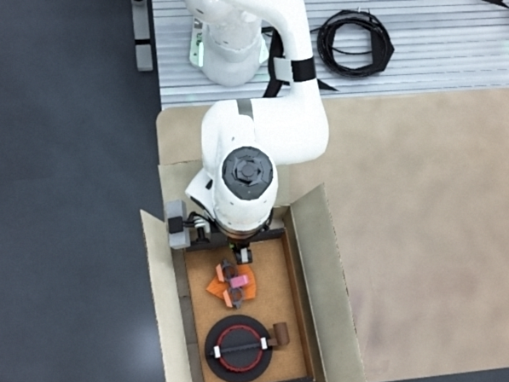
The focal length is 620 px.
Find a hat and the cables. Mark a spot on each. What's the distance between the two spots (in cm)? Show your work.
Hat: at (244, 332), depth ≈ 109.9 cm
Cables: at (368, 74), depth ≈ 147.4 cm
Offset in the image plane ≈ 62.9 cm
Depth offset = 147.4 − 109.9 = 37.5 cm
Straight-line distance = √(offset in the image plane² + depth offset²) = √(62.9² + 37.5²) = 73.2 cm
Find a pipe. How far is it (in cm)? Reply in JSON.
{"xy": [281, 331], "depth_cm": 109.2}
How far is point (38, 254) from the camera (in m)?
2.098
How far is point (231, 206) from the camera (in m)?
0.827
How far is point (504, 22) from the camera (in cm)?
157.7
